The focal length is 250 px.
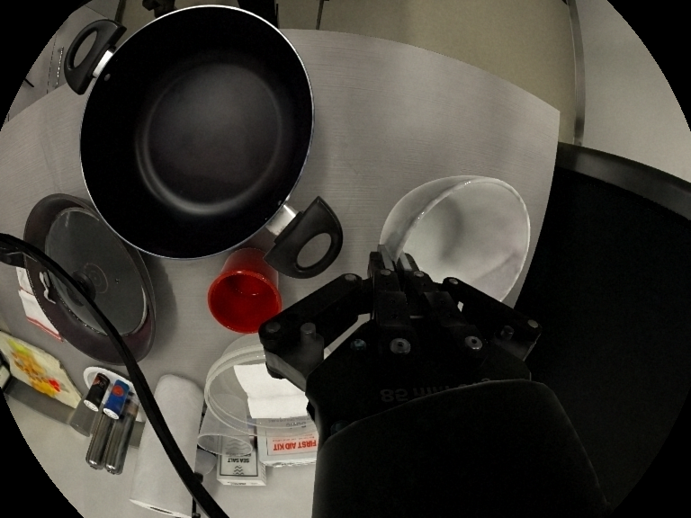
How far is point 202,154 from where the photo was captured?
0.261 m

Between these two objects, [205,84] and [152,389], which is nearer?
[205,84]

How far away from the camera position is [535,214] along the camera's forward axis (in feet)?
1.396

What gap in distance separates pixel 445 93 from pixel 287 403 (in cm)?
57.9

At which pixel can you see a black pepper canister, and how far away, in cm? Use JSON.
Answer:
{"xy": [104, 382], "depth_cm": 35.0}

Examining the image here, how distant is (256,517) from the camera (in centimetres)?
31.4

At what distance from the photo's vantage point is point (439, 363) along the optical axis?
78mm

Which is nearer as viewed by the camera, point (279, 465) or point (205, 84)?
point (205, 84)

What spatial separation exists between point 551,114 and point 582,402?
0.643 meters

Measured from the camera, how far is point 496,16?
0.886 m

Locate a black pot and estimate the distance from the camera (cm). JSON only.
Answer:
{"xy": [161, 164], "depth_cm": 25.0}

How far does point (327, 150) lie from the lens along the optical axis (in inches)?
11.80

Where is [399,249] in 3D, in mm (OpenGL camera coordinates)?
(30, 5, -142)

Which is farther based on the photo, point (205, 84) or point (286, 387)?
point (286, 387)

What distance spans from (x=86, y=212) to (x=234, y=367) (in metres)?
0.348

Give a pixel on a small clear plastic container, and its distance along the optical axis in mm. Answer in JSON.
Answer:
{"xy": [209, 438], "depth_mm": 395}

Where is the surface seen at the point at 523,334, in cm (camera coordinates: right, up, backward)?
(7.9, -3.4, -9.0)

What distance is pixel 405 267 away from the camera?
0.137 metres

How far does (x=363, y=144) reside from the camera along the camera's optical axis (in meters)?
0.305

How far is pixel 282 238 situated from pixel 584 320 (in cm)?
63.4
